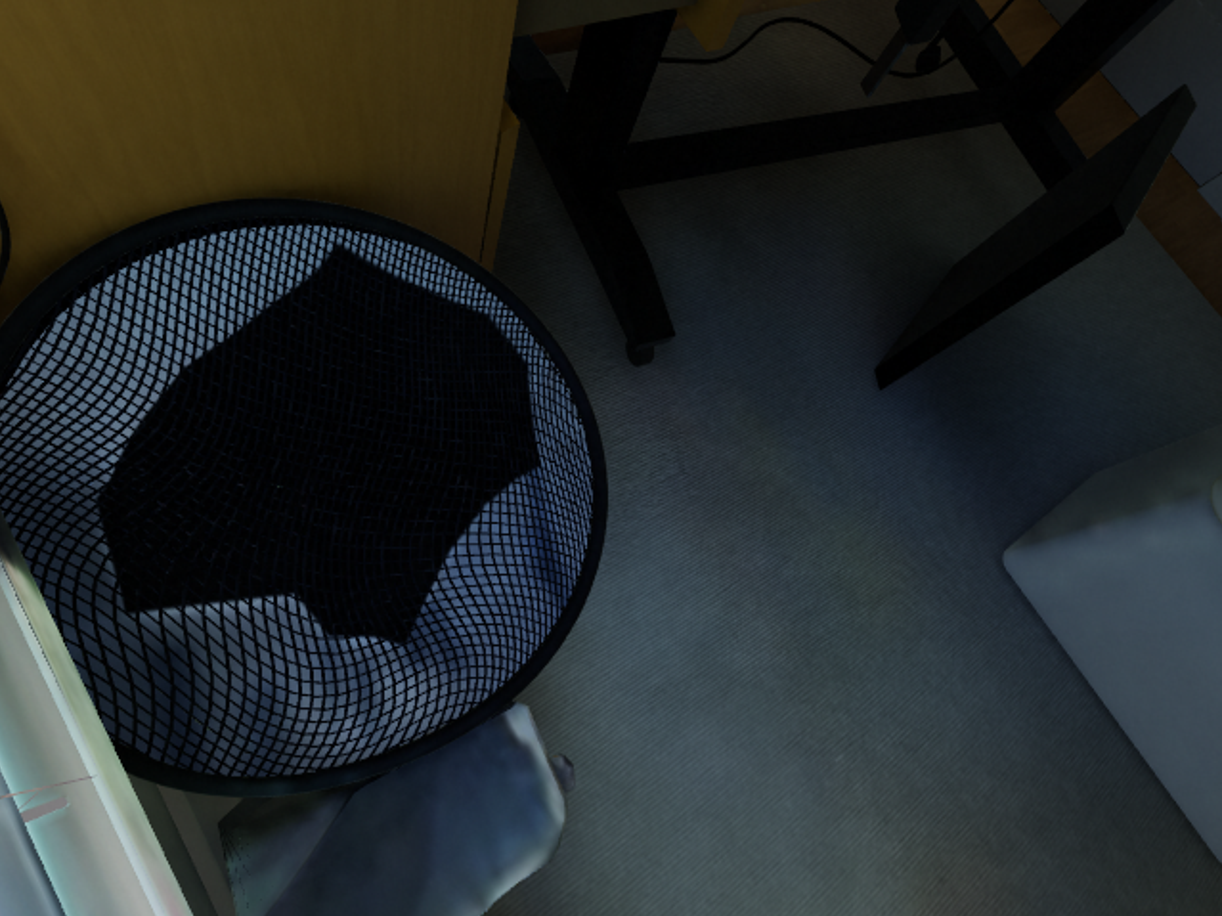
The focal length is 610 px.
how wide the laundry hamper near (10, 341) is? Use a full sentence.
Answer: The real width of the laundry hamper near (10, 341) is 37.1 cm.
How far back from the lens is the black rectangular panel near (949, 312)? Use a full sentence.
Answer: The image puts the black rectangular panel near (949, 312) at a depth of 101.7 cm.
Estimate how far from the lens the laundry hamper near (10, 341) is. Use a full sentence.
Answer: In this image, the depth of the laundry hamper near (10, 341) is roughly 35.2 cm.
